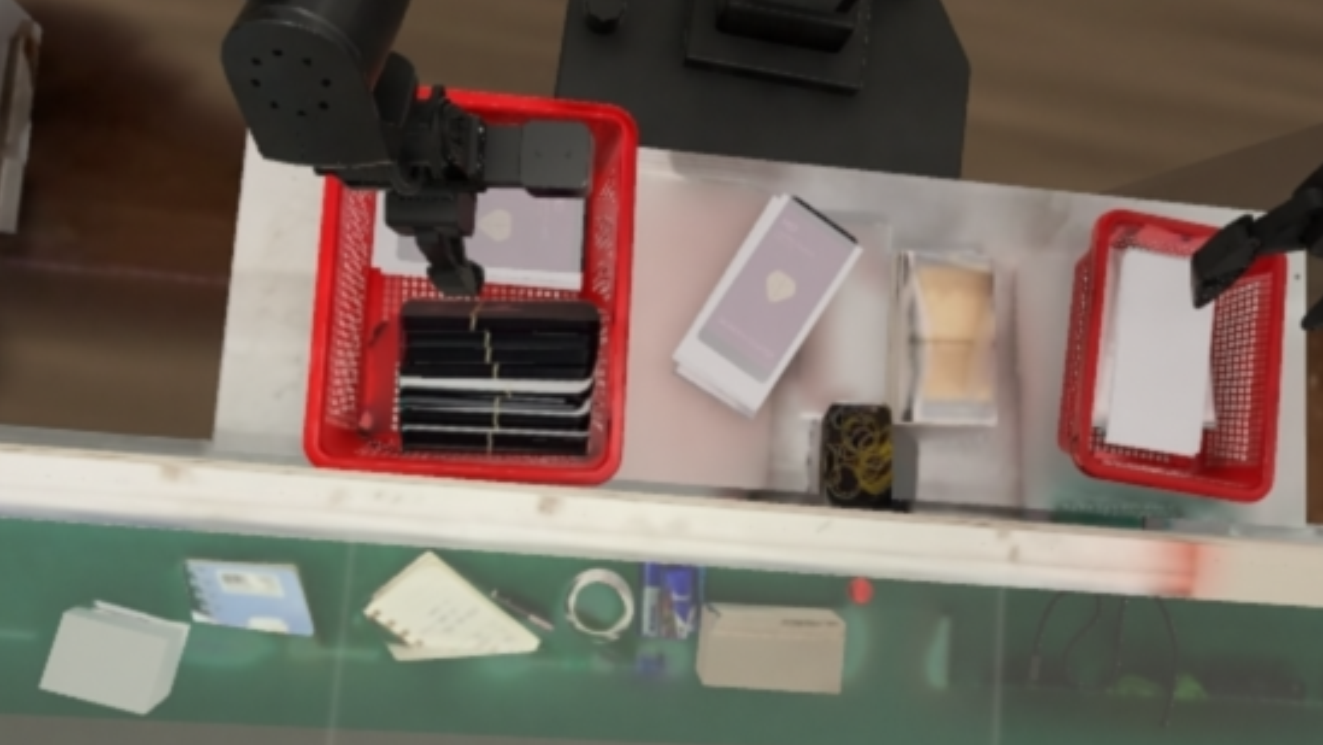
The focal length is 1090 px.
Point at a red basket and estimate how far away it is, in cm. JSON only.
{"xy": [1206, 466], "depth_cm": 103.3}
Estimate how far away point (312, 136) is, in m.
0.60
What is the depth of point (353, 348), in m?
0.92
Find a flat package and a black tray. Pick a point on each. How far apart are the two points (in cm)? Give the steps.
Flat package: pixel (801, 276), depth ≈ 97.6 cm
Black tray: pixel (849, 476), depth ≈ 97.8 cm
Offset across the image ≈ 18.4 cm
Depth offset = 97.8 - 97.6 = 0.2 cm
Distance = √(offset across the image² + depth offset²) = √(18.4² + 0.2²) = 18.4 cm
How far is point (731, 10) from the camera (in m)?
1.41
